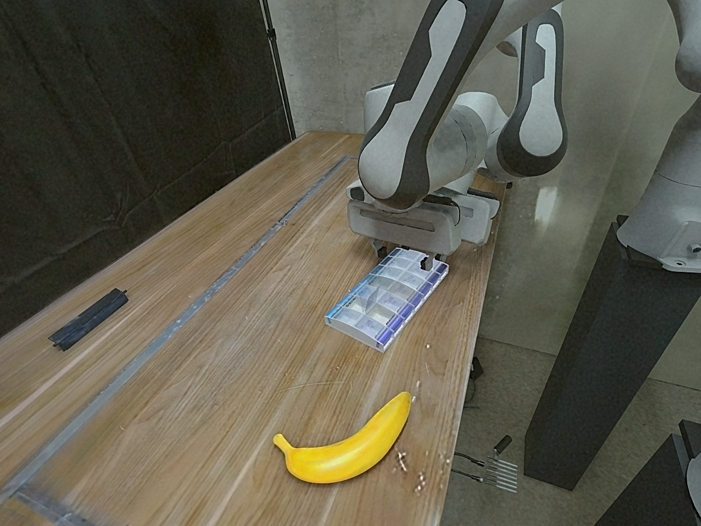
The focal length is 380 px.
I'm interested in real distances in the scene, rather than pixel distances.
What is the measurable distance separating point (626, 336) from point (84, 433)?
3.200 feet

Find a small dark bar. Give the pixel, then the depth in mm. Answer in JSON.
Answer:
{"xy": [84, 324], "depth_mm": 623}

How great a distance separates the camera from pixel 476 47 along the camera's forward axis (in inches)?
12.70

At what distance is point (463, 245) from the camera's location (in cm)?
76.4

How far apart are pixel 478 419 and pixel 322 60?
4.549 ft

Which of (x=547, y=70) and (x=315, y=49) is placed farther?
(x=315, y=49)

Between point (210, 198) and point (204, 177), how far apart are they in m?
0.057

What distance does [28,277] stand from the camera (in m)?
0.650

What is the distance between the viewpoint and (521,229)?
1.334m

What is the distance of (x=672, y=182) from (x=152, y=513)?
2.893ft

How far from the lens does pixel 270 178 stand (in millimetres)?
1096

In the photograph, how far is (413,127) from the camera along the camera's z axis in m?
0.382

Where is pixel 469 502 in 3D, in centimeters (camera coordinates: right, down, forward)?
(37.0, 74.2, 116.8)

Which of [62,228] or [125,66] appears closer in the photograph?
[62,228]

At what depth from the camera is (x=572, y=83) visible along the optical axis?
1.047 m

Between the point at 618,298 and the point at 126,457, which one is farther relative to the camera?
the point at 618,298

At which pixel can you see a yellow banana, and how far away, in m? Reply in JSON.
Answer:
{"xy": [340, 467], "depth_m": 0.400}

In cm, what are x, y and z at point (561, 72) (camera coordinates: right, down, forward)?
(31.8, -28.8, 56.7)

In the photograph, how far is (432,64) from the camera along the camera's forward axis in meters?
0.344
